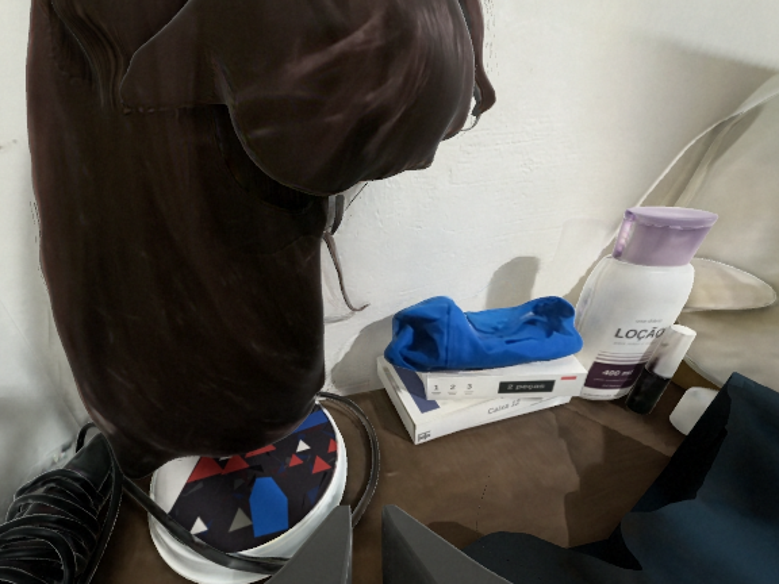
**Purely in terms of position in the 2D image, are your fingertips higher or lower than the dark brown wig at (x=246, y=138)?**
Lower

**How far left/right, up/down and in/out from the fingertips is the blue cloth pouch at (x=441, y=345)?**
7.4 cm to the right / 1.5 cm up / 19.1 cm forward

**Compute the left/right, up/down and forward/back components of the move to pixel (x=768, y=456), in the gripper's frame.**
25.4 cm to the right / 4.5 cm down / 13.0 cm forward

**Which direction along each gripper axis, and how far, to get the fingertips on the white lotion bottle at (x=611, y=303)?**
22.6 cm to the right / 4.9 cm up / 20.5 cm forward

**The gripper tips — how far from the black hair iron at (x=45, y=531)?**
20.7 cm

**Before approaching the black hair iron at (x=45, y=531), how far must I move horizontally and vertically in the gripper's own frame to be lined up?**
16.2 cm to the left / 7.3 cm down

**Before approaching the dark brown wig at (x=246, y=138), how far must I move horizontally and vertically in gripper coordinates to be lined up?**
3.5 cm to the left / 9.9 cm up

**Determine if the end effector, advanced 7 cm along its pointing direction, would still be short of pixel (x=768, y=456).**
Yep

